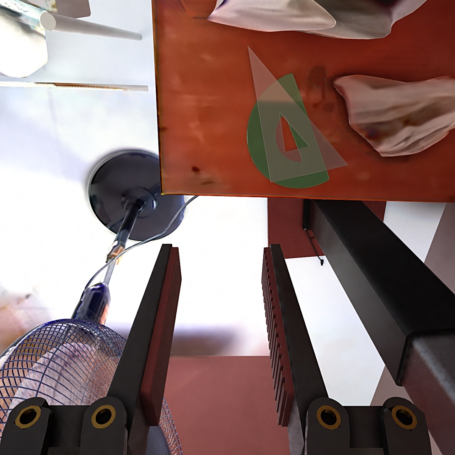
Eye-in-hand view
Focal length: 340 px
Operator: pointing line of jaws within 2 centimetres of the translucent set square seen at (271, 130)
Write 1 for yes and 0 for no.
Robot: 0
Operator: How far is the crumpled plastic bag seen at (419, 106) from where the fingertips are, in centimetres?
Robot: 19.7 centimetres
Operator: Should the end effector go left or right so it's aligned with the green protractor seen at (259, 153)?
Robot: right
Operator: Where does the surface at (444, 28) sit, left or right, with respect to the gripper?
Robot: right
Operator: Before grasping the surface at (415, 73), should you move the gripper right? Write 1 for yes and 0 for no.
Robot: 1
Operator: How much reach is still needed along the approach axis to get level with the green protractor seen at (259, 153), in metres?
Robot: 0.164 metres
